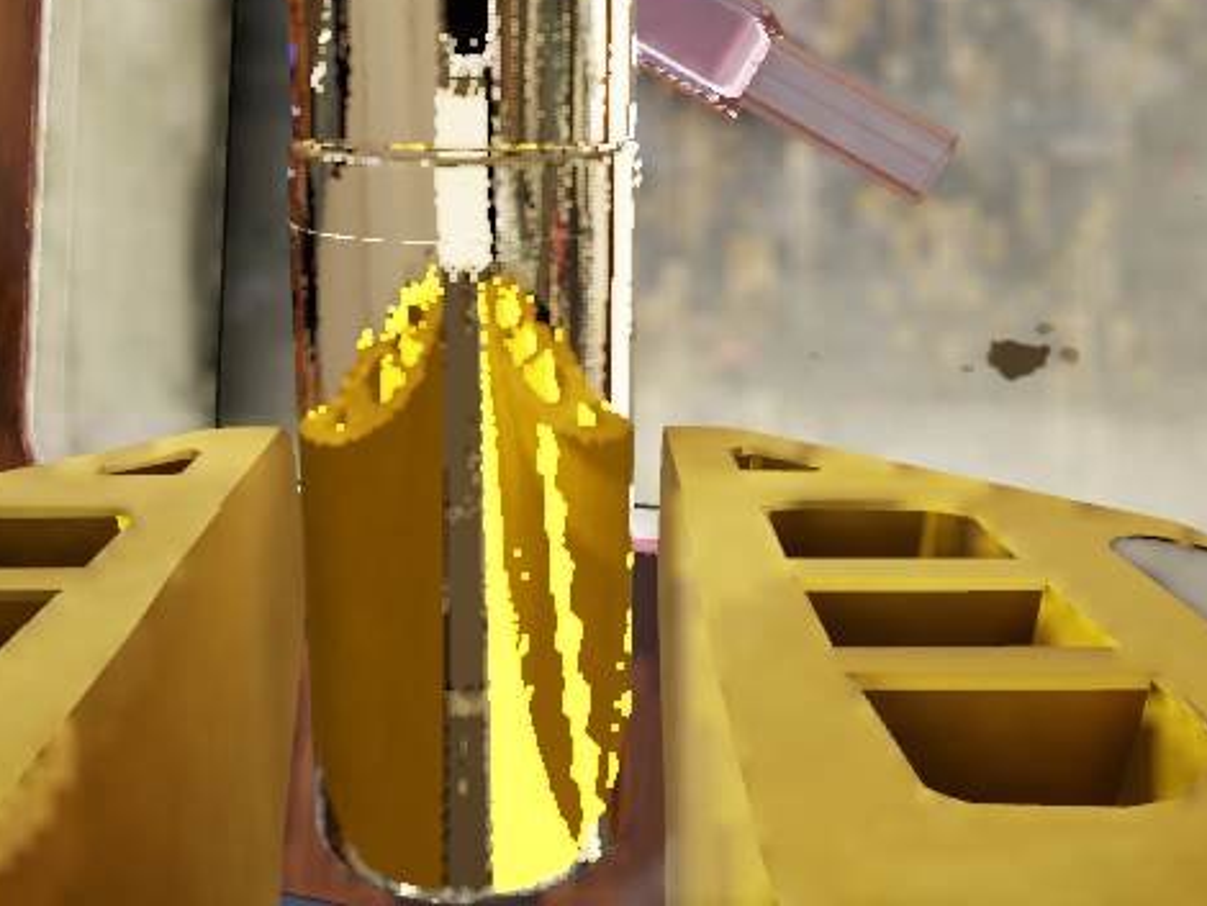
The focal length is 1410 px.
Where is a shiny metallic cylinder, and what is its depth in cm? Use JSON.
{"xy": [417, 568], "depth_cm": 8.1}
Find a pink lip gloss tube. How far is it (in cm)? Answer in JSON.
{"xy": [712, 52], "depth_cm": 23.5}
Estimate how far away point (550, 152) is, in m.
0.08
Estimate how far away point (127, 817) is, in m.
0.06
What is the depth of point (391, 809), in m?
0.09
